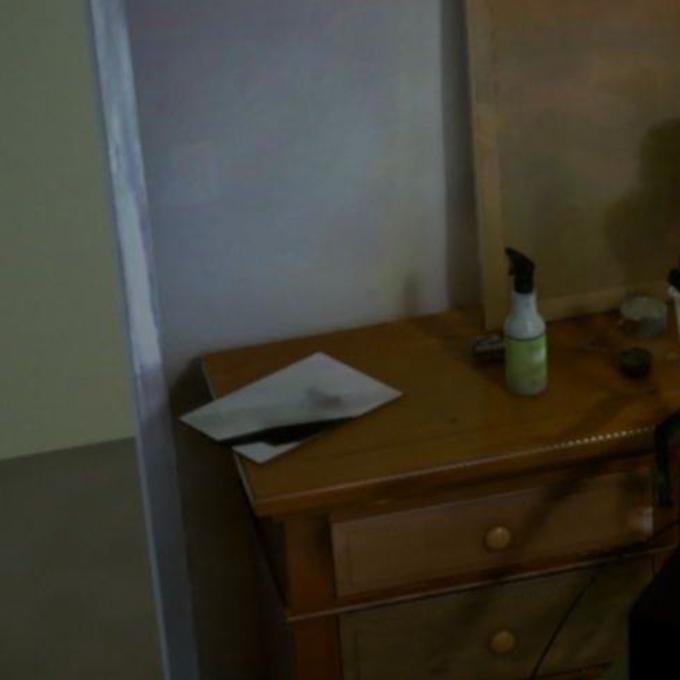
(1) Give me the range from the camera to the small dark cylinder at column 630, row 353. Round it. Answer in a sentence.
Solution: The small dark cylinder at column 630, row 353 is at a depth of 4.5 metres.
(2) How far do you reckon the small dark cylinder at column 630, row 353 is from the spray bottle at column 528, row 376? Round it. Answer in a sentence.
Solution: Measured in 3D, the distance from the small dark cylinder at column 630, row 353 to the spray bottle at column 528, row 376 is 0.2 metres.
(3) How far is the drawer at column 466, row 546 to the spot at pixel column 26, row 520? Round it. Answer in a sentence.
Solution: Taking depth into account, the drawer at column 466, row 546 and the spot at pixel column 26, row 520 are 1.7 metres apart.
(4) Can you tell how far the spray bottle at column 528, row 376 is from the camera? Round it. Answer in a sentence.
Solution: The distance between the lens and the spray bottle at column 528, row 376 is 4.4 metres.
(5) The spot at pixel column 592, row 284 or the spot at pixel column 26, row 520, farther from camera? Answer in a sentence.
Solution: Of the spot at pixel column 592, row 284 and the spot at pixel column 26, row 520, the more remote from the camera is the spot at pixel column 26, row 520.
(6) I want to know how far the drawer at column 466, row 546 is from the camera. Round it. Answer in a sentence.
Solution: The drawer at column 466, row 546 sits 4.4 metres from the camera.
